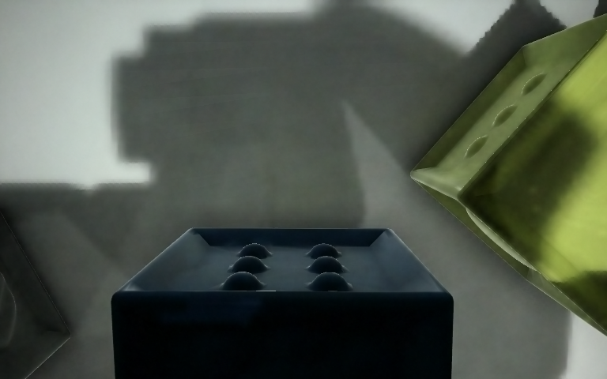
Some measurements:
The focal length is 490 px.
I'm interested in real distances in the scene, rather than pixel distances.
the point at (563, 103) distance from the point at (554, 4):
66 mm
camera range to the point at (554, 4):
152 mm
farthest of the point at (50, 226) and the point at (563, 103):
the point at (50, 226)
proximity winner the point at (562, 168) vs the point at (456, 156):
the point at (562, 168)
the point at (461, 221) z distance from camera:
158 mm
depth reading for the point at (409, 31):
154 mm
